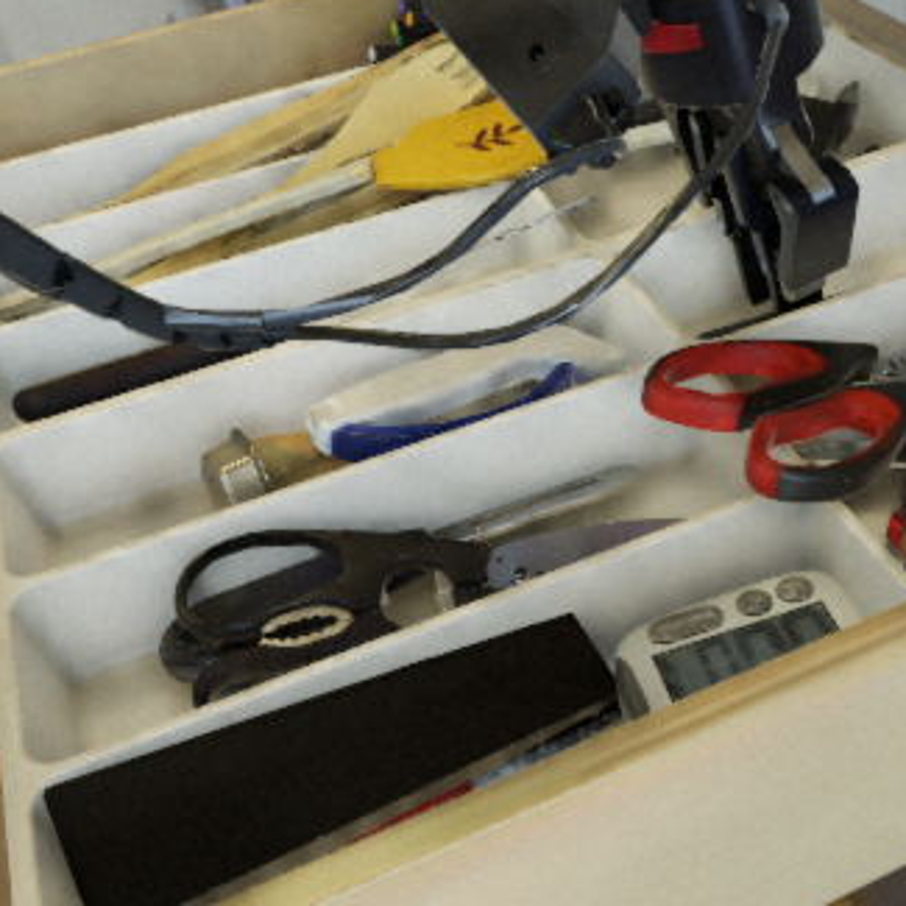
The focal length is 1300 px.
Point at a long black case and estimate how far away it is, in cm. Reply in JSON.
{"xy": [241, 807], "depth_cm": 40.1}
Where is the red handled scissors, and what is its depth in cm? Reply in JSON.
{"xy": [779, 408], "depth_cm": 47.4}
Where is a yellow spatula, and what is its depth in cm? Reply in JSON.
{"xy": [425, 157], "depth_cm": 66.8}
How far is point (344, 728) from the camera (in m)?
0.413
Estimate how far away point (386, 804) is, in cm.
41.3
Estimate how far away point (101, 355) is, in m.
0.622
